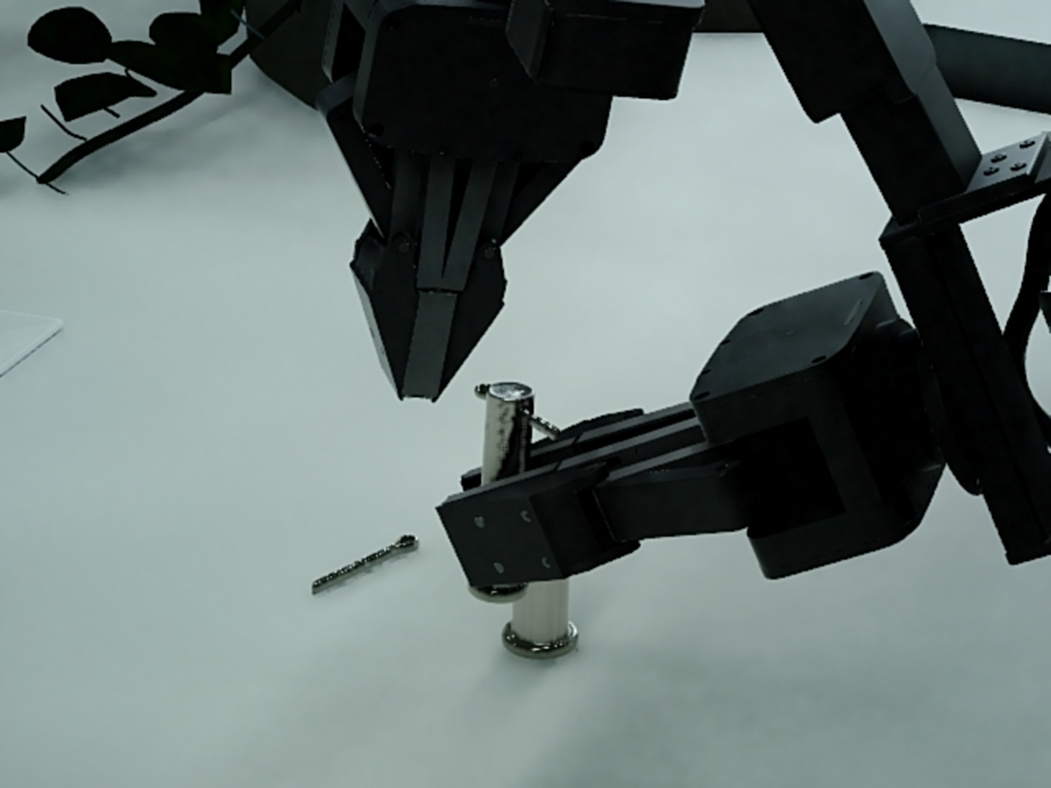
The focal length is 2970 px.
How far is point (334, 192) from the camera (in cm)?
142.7
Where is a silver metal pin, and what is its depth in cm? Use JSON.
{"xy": [500, 447], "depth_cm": 84.4}
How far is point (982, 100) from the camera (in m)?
1.560
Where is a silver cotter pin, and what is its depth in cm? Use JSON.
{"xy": [413, 542], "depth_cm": 108.1}
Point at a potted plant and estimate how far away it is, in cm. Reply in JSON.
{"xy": [68, 33], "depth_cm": 145.3}
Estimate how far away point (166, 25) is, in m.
1.448
